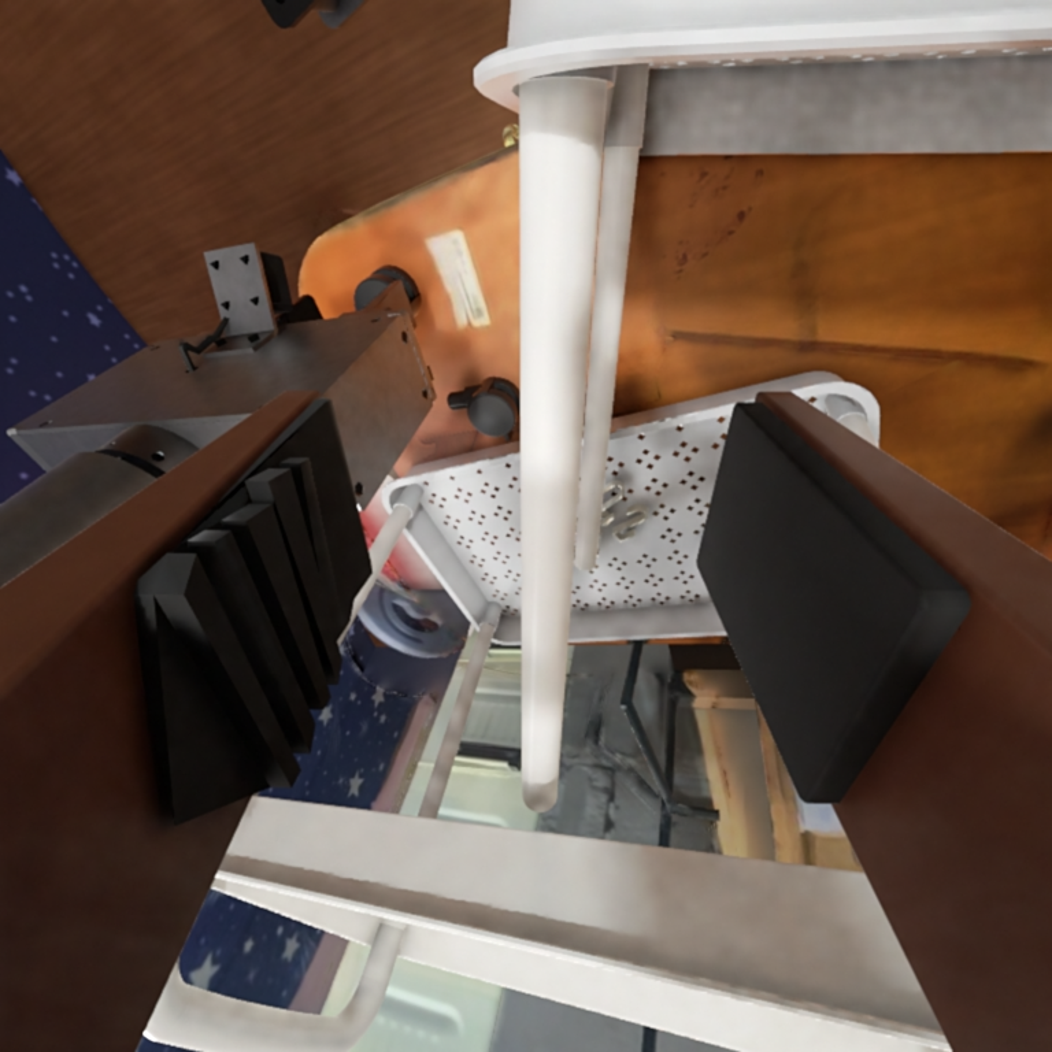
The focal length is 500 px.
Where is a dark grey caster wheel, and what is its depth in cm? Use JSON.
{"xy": [503, 400], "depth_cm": 34.7}
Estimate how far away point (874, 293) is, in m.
0.279
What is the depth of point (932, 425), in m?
0.323
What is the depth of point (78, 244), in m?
1.059
